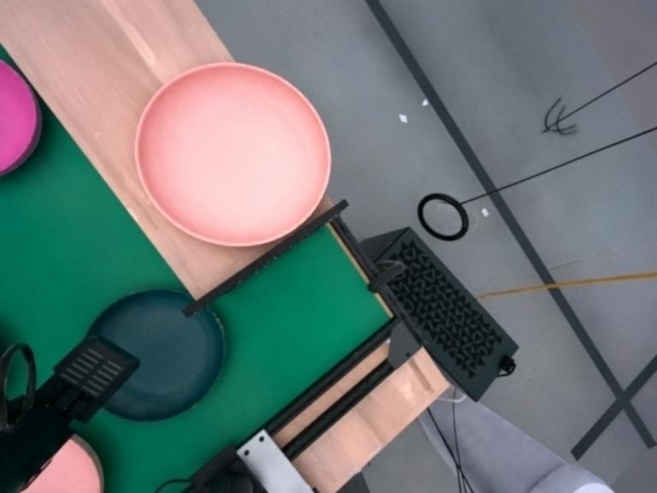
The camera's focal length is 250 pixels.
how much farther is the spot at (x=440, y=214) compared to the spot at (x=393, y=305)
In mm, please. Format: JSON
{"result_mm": 886}

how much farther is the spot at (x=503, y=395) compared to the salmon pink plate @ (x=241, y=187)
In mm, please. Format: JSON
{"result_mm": 1083}

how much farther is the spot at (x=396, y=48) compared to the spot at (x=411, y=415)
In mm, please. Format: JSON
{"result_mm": 870}

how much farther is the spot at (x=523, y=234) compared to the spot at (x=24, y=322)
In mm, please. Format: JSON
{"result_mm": 1075}

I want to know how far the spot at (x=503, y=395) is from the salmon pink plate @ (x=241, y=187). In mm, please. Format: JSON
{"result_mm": 1766}

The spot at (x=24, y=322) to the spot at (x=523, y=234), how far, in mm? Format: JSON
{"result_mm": 1931}

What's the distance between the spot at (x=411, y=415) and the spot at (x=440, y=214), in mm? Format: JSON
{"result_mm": 1105}

